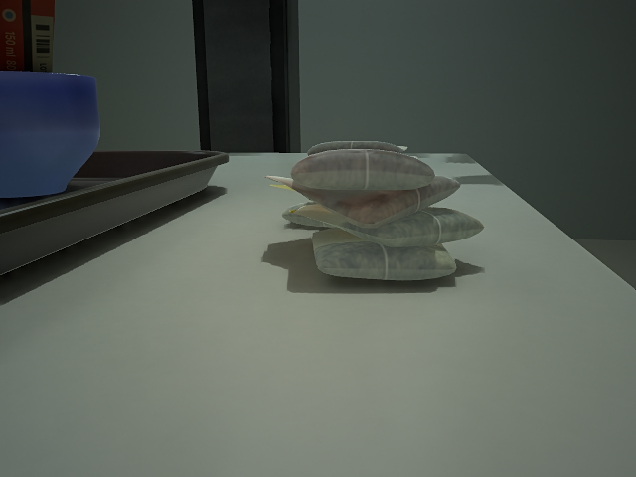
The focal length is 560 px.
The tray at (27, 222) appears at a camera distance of 15 centimeters.
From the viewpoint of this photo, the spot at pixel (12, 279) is 16 centimeters away.
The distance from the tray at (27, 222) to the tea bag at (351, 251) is 8 centimeters.
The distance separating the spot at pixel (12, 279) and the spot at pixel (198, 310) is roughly 6 centimeters.
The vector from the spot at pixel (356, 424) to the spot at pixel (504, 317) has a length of 6 centimeters.
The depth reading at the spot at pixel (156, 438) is 8 centimeters.
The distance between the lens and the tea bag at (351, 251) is 15 centimeters.
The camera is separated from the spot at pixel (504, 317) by 13 centimeters.
